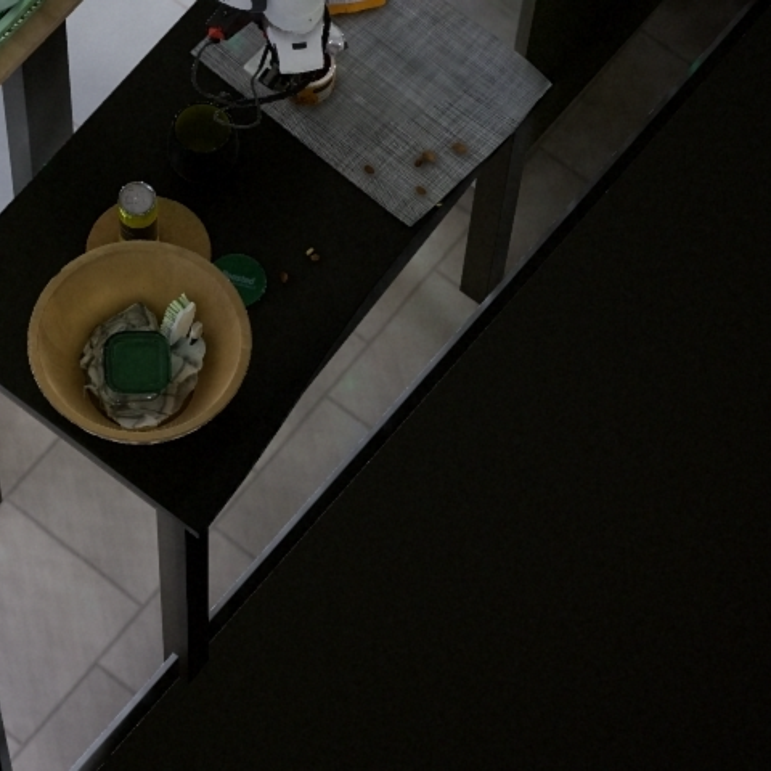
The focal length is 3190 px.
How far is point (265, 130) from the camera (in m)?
4.766
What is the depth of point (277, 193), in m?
4.723
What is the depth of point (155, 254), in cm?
452.3
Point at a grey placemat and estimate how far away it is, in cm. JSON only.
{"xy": [439, 100], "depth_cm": 478.7}
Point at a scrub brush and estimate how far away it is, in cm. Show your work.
Pixel: (175, 317)
Opposite edges: (167, 309), (197, 339)
Span in the image = sqrt((197 - 167)^2 + (339 - 309)^2) = 42 px
Real span ≈ 6.0 cm
Depth = focal length * real span / span in the image = 3190 * 6.0 / 42 = 455.7 cm
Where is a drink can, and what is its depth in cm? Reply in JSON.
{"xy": [134, 224], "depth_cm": 456.0}
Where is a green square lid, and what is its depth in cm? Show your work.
Pixel: (126, 363)
Opposite edges: (104, 363), (171, 363)
Span in the image = 171 - 104 = 67 px
Real span ≈ 9.5 cm
Depth = focal length * real span / span in the image = 3190 * 9.5 / 67 = 452.3 cm
